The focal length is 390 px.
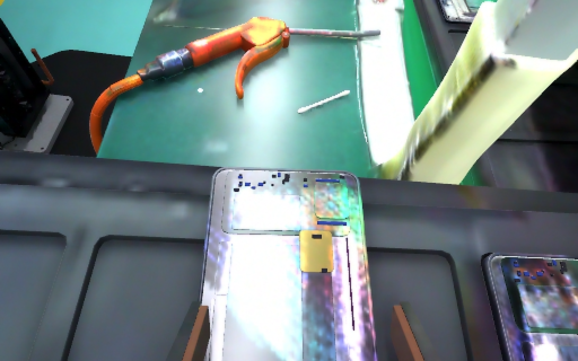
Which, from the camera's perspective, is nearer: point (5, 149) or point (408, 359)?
point (408, 359)

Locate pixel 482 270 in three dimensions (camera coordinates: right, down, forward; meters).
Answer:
(0.100, 0.046, 0.203)

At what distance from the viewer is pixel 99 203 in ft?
0.673

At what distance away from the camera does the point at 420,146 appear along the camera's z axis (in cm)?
33.0

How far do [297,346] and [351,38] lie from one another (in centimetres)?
46.9

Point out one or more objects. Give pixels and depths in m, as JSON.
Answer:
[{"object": "orange hose", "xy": [98, 139], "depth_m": 0.498}, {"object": "air blow gun", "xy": [266, 36], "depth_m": 0.501}]

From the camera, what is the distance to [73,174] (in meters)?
0.241

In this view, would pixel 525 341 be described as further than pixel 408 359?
Yes

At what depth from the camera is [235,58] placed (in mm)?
511

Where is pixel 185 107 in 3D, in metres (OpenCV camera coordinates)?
(-0.121, -0.086, 0.463)

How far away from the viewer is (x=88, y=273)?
188mm

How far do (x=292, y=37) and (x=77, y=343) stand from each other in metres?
0.461

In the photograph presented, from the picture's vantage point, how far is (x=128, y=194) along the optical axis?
0.685 feet

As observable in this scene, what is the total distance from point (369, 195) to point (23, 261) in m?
0.190

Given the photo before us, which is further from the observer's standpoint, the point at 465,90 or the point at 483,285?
the point at 465,90

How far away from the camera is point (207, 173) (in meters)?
0.247

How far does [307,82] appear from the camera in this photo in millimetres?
497

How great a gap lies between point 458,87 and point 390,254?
143 mm
